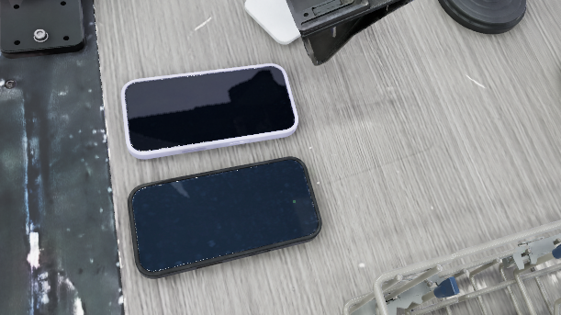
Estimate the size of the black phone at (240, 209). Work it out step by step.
Actual size ≈ 15.1 cm
Opposite edges: (131, 235), (313, 192)
Apparent size = √((313 - 131)² + (235 - 192)²) = 187 px
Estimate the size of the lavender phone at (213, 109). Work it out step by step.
Actual size ≈ 15.1 cm
Opposite edges: (124, 121), (293, 100)
Apparent size = √((293 - 124)² + (121 - 100)²) = 170 px
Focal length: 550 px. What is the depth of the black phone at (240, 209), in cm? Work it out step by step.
Depth = focal length · actual size / apparent size = 550 · 15.1 / 187 = 44.4 cm
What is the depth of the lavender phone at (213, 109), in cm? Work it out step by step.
Depth = focal length · actual size / apparent size = 550 · 15.1 / 170 = 48.9 cm
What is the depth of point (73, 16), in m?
0.518
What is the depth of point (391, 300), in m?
0.381
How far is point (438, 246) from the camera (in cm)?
49.7
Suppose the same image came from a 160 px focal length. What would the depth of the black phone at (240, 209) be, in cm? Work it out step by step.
Depth = focal length · actual size / apparent size = 160 · 15.1 / 187 = 12.9 cm
